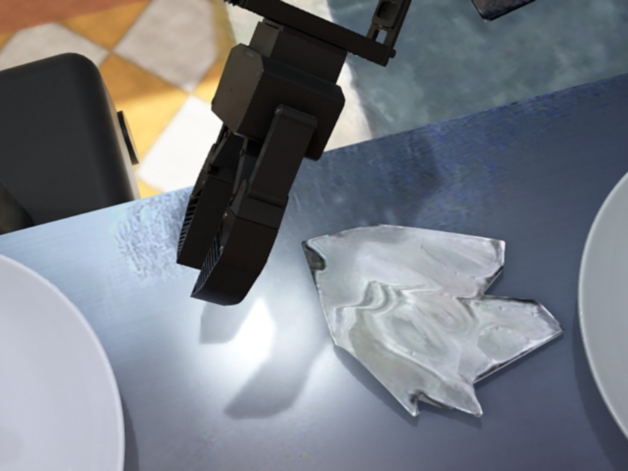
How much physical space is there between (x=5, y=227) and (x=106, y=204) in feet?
0.705

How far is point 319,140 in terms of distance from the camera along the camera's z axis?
50.6 cm

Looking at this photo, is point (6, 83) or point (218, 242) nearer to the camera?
point (218, 242)

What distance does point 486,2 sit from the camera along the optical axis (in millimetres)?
1699

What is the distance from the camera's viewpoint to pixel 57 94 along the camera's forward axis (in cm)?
139.2

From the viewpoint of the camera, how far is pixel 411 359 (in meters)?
0.621

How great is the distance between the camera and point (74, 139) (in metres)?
1.364

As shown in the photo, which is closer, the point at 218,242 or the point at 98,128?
the point at 218,242

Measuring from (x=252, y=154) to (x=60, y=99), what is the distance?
969 mm

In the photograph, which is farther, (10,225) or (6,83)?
(6,83)

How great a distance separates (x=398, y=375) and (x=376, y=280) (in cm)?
7.4

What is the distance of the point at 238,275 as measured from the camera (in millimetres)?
506

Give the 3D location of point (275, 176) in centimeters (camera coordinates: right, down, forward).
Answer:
(-2.2, -3.3, 49.1)

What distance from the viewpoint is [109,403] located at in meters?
0.595

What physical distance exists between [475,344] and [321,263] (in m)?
0.134

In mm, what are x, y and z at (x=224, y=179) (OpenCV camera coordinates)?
(-58, -37, 569)

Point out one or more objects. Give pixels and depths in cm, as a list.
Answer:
- crumpled white napkin (425, 352): 63.8 cm

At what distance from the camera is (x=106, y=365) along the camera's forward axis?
1.962 feet
